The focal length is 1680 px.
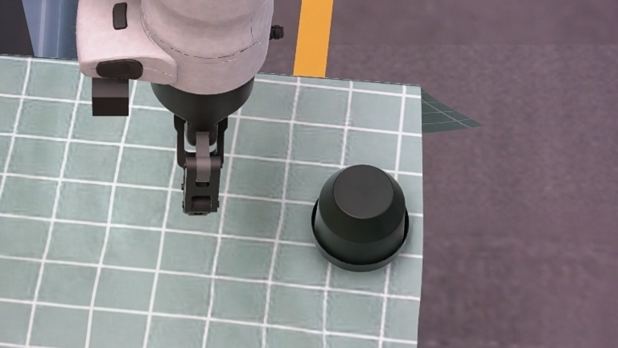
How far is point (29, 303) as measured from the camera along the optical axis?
1.398m

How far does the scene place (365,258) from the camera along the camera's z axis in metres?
1.400

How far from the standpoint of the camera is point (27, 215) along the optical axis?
143.6cm

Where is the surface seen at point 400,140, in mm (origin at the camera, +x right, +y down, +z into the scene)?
(80, -29, 1478)

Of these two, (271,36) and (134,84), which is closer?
(271,36)

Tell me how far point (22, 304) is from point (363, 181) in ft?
0.987

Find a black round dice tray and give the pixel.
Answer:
(349, 267)

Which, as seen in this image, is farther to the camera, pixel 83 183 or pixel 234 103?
pixel 83 183

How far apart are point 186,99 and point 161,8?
9.6 centimetres

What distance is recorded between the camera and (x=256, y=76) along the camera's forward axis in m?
1.506

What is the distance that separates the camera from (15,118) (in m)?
1.480

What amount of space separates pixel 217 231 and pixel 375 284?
14.2cm

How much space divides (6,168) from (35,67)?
10.4cm

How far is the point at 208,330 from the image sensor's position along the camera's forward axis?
1390mm

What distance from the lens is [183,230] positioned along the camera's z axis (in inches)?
56.39

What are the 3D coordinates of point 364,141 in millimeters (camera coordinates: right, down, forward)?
(49, -29, 1477)

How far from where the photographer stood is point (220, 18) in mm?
1067

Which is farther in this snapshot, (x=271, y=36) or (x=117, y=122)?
(x=117, y=122)
